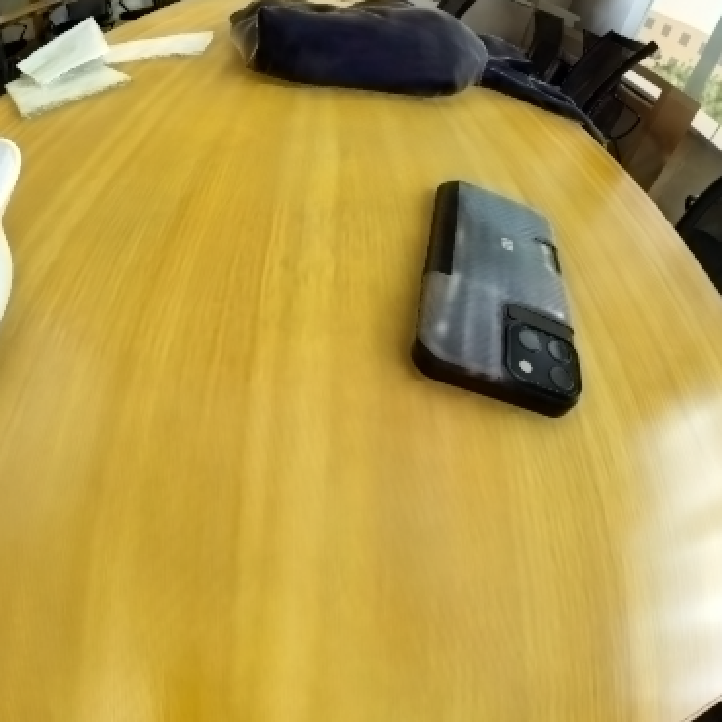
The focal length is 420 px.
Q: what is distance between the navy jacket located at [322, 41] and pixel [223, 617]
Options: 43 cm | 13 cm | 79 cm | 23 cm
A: 43 cm
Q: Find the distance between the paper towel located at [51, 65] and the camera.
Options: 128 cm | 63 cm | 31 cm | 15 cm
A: 31 cm
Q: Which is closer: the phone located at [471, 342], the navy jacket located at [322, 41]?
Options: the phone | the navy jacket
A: the phone
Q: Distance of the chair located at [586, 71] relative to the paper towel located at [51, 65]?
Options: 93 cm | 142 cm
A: 142 cm
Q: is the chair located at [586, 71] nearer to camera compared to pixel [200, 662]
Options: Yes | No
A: No
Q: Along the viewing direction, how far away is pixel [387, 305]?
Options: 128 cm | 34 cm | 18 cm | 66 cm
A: 18 cm
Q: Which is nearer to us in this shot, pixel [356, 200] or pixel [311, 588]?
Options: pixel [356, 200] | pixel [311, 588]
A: pixel [311, 588]
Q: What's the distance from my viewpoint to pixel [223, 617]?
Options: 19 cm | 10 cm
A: 10 cm
